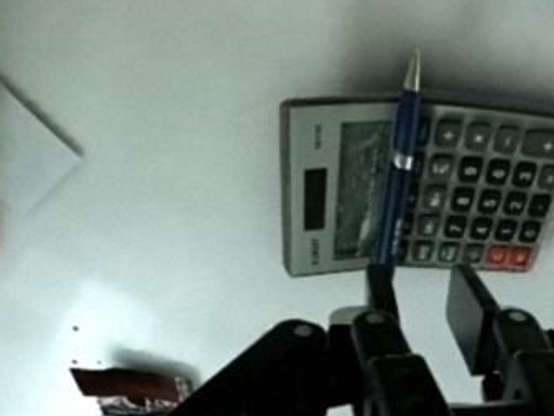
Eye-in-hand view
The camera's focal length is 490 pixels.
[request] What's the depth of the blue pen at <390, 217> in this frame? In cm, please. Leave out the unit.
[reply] 22.7
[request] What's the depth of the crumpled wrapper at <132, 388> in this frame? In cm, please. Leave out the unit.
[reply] 39.3
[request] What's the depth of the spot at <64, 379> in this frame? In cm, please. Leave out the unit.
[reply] 44.2
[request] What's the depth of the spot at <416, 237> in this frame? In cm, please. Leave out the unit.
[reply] 24.7
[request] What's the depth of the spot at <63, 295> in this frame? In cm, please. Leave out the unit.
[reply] 35.2
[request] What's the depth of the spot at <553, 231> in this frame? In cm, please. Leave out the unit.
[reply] 24.8
